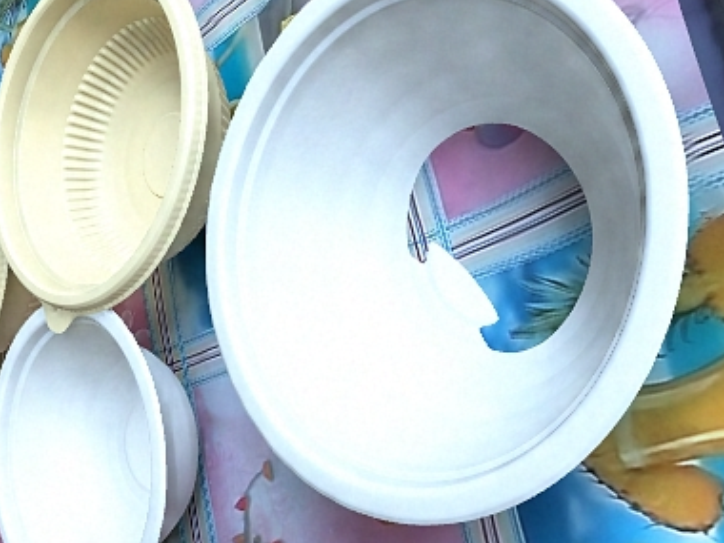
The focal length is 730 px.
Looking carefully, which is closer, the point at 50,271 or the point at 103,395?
the point at 50,271

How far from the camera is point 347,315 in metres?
0.256

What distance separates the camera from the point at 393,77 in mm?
237

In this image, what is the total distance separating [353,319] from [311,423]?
48 millimetres

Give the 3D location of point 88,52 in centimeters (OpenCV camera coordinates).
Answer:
(-12.9, -10.4, 35.8)

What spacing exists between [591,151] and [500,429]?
3.39 inches

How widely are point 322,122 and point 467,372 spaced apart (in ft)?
0.315

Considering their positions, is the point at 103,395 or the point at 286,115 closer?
the point at 286,115

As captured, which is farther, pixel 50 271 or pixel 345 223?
pixel 50 271

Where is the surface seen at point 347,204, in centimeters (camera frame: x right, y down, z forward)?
(-0.5, -2.4, 26.1)

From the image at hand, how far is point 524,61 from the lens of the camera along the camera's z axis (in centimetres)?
21.2

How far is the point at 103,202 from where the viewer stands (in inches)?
14.67

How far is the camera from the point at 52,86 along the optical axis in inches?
14.27

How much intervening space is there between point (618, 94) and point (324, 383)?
0.127 m

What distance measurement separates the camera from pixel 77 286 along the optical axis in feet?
1.056

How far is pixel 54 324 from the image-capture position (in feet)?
1.062

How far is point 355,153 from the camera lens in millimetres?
255
